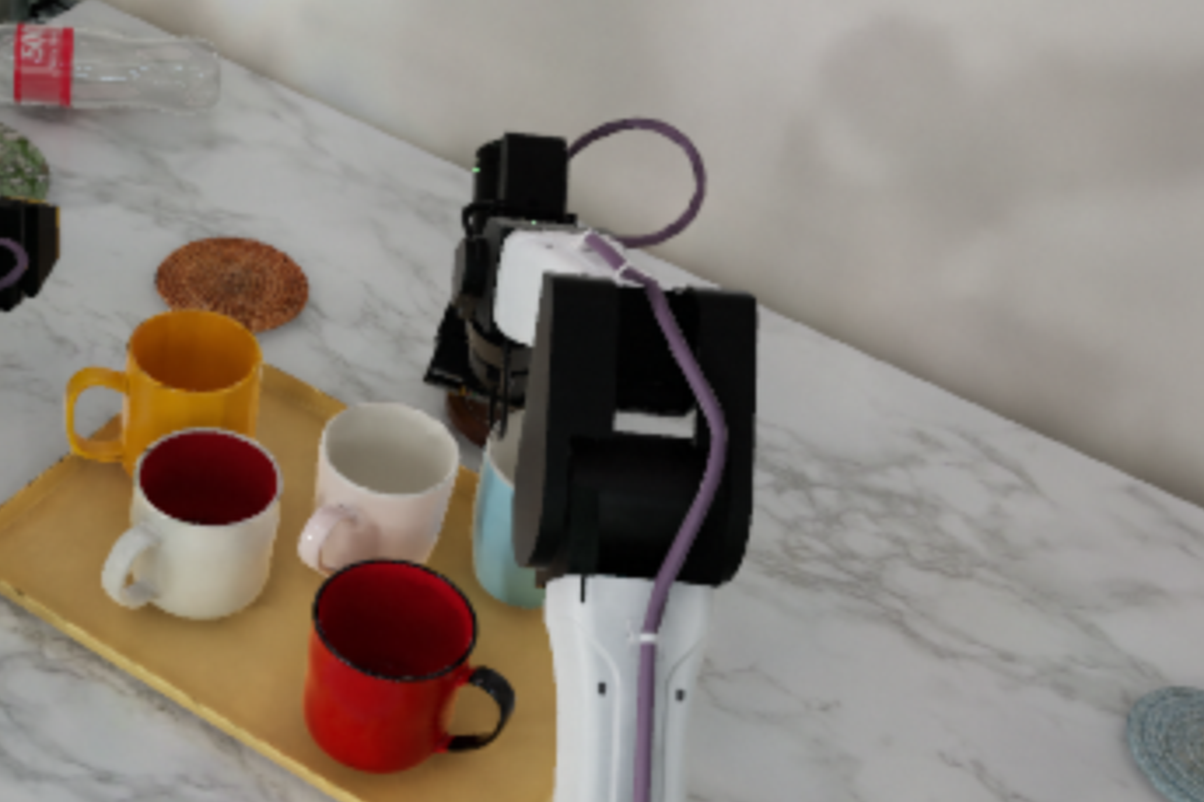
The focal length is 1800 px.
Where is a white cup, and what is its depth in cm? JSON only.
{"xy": [232, 506], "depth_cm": 109.4}
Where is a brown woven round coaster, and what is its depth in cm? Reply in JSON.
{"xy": [225, 285], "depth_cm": 128.9}
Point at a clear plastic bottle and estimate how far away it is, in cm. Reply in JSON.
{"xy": [57, 61], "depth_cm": 138.5}
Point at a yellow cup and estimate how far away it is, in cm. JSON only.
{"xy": [183, 365], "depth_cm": 113.5}
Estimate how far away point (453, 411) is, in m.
1.22
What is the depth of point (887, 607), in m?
1.15
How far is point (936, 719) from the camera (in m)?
1.09
